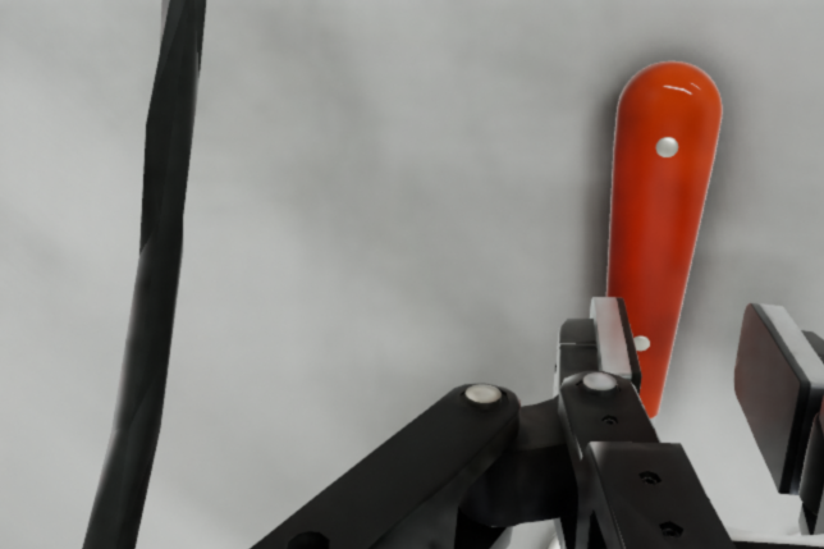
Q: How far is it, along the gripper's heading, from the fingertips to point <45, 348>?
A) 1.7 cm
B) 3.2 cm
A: B
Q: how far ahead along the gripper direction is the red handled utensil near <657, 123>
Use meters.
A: 0.008 m.
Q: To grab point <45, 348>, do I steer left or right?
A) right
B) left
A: B
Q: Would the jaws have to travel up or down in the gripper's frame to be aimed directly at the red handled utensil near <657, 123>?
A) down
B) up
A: B
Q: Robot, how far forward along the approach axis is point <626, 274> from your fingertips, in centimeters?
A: 1.6 cm.
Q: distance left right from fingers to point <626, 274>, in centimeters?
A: 1.0 cm to the left.
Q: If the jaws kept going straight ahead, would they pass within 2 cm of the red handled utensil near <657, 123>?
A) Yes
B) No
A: B
